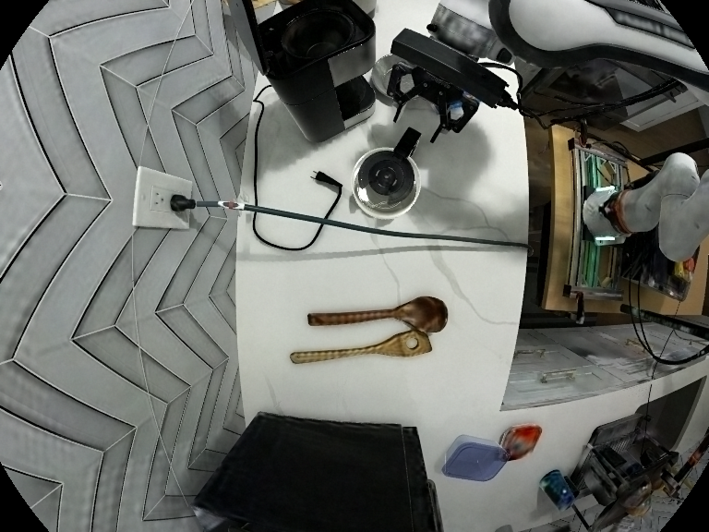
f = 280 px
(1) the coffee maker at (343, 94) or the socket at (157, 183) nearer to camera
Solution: the socket
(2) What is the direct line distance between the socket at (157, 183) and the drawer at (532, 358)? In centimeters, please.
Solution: 123.1 centimetres
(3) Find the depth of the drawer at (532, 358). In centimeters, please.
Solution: 89.9 centimetres
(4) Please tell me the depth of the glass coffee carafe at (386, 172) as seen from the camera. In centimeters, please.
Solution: 43.9 centimetres
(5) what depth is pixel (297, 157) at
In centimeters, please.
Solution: 54.7 centimetres
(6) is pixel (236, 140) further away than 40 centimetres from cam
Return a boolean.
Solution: true
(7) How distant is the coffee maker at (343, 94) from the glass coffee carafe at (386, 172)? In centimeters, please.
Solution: 20.5 centimetres
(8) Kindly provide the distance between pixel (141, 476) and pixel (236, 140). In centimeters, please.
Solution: 63.5 centimetres
